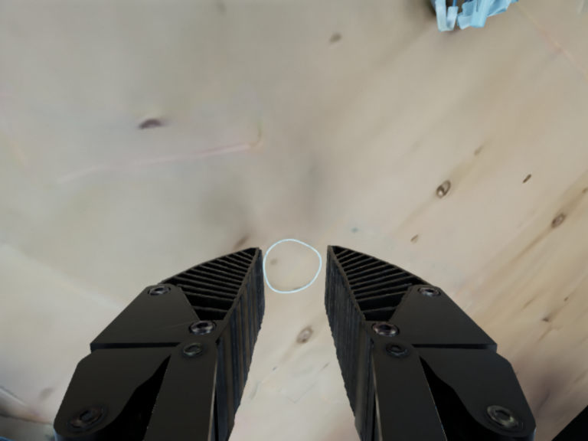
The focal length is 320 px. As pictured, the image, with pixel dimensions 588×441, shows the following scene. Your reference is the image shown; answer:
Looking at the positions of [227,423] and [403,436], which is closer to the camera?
[403,436]

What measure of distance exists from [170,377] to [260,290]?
68 mm

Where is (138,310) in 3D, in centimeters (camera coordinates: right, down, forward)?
(-3.6, 2.1, 7.3)

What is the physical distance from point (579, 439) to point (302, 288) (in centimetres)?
42.6

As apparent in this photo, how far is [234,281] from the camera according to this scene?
0.093m

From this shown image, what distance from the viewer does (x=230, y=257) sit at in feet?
0.378

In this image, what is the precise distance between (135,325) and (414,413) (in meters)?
0.055

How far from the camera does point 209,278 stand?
9.9 centimetres

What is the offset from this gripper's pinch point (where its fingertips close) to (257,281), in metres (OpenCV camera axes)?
(-0.013, -0.002, -0.020)

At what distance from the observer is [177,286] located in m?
0.089

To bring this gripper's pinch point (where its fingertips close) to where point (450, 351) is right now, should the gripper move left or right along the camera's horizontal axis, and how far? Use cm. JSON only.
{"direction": "right", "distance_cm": 2.8}

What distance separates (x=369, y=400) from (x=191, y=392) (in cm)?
3.4

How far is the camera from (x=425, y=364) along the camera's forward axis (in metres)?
0.055

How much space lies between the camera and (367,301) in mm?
81

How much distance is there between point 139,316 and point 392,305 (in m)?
0.062

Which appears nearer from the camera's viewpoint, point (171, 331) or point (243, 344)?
point (171, 331)

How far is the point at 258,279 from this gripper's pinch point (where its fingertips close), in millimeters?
24

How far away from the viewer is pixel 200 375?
50mm

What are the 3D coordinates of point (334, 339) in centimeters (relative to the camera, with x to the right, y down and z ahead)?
(1.3, 3.9, 10.4)

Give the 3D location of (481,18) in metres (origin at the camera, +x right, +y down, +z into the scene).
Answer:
(0.067, -0.072, 0.112)

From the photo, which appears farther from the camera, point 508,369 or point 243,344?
point 243,344

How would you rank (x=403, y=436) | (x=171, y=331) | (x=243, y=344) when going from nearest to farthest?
(x=403, y=436) → (x=171, y=331) → (x=243, y=344)

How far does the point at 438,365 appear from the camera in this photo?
0.054 meters

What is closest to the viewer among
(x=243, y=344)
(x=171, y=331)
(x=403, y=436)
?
(x=403, y=436)

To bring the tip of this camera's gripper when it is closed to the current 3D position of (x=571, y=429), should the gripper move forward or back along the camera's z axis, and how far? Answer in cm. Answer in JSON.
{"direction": "forward", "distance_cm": 23.5}

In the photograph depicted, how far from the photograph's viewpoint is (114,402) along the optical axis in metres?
0.045

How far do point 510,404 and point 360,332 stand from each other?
2.8cm
